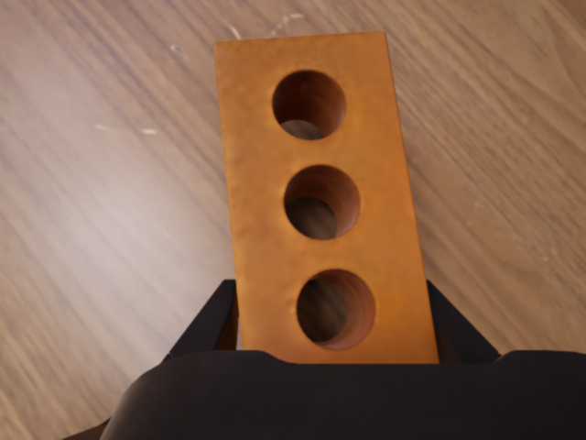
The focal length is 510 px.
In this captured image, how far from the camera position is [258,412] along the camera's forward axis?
3.4 cm

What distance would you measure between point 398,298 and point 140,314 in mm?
99

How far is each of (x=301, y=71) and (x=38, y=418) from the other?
146mm

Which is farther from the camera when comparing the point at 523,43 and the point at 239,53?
the point at 523,43

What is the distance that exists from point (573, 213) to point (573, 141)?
0.098 ft

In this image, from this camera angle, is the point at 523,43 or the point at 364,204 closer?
the point at 364,204

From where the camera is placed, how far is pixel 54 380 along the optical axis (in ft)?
0.582

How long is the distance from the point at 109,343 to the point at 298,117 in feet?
0.343

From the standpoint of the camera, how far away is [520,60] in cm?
21.1

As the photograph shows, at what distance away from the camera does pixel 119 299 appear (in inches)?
7.23

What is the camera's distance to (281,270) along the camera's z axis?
0.130 meters

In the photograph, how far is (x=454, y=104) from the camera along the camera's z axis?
0.206m

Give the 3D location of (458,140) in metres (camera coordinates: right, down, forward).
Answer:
(0.066, -0.032, 0.203)

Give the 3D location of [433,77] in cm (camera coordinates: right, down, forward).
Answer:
(5.8, -5.8, 20.7)

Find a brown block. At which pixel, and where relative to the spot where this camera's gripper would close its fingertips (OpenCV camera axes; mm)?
(373, 235), offset (13, -18, -20)

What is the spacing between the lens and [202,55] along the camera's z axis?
20.2cm

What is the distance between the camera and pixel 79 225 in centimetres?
18.7

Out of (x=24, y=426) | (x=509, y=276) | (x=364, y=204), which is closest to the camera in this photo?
(x=364, y=204)
